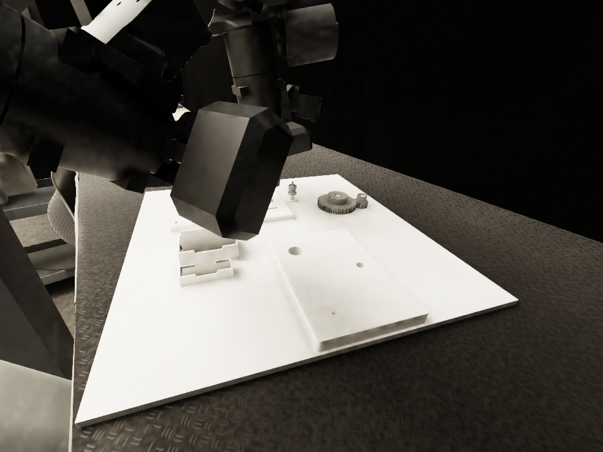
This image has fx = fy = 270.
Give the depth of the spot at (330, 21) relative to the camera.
0.309 meters
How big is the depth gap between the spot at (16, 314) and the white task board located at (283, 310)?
0.146 meters
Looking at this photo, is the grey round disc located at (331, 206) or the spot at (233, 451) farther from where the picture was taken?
the grey round disc located at (331, 206)
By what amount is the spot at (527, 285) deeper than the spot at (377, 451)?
0.150 meters
